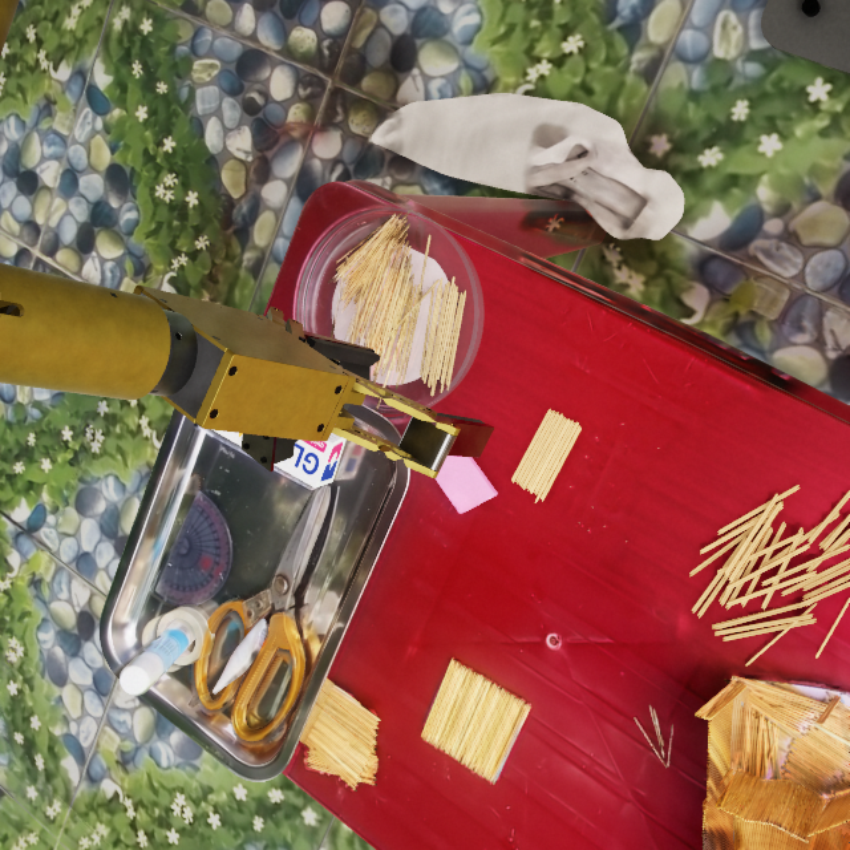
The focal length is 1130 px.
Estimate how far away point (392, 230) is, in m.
0.784
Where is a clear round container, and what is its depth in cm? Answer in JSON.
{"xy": [323, 270], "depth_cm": 82.5}
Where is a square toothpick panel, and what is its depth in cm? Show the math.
Position in the image: (477, 724)
Opposite edges: (435, 698), (512, 745)
Apparent size = sqrt((512 - 435)^2 + (745 - 698)^2) = 90 px
Actual size: about 6.4 cm
Distance from the camera = focal length * actual size / apparent size = 1130 * 6.4 / 90 = 80.4 cm
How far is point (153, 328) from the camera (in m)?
0.516
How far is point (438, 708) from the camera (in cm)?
79.8
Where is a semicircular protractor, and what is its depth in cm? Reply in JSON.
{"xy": [194, 561], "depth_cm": 89.8}
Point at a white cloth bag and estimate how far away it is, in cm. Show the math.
Position in the image: (579, 160)
Opposite edges: (520, 192), (555, 99)
Apparent size = sqrt((555 - 520)^2 + (192 - 99)^2) = 99 px
Actual size: about 10.2 cm
Distance from the camera = focal length * actual size / apparent size = 1130 * 10.2 / 99 = 116.4 cm
